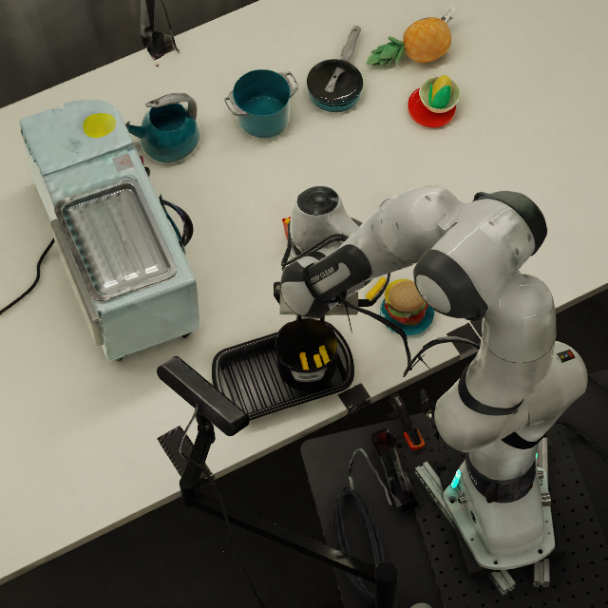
Looking at the spot at pixel (541, 387) and the light blue toaster oven near (85, 139), what sits nearer the lens is the spot at pixel (541, 387).
Seen from the camera, the black saucepan near (294, 337) lies at a depth of 11.0 ft.
The depth of the metal tray near (104, 219) is 10.8 ft.
The distance from the camera to the teal pot near (249, 98) is 12.0 ft.
The camera sees the teal kettle near (168, 131) at a depth of 11.6 ft.
The estimated depth of the orange pineapple near (425, 31) from the camera is 12.0 ft.
As the crow flies, the orange pineapple near (425, 31) to the light blue toaster oven near (85, 139) is 2.4 ft.
